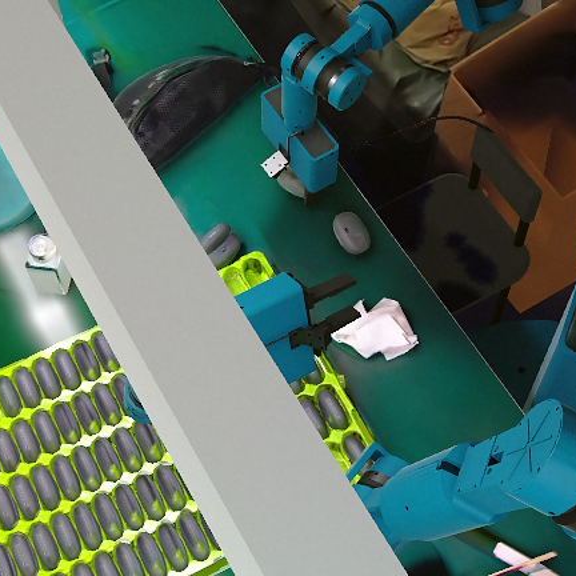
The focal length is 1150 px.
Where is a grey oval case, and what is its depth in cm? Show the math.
Location: (156, 514)
Edges: (138, 475), (160, 519)
Size in the image = sqrt((160 - 138)^2 + (519 - 475)^2) = 49 px
Real size ≈ 6.7 cm
Depth = focal length * real size / size in the image = 1150 * 6.7 / 49 = 157.2 cm
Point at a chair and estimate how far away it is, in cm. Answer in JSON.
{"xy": [447, 256], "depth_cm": 204.6}
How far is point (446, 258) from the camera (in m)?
2.045
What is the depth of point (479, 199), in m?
2.092
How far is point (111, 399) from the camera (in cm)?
162.0
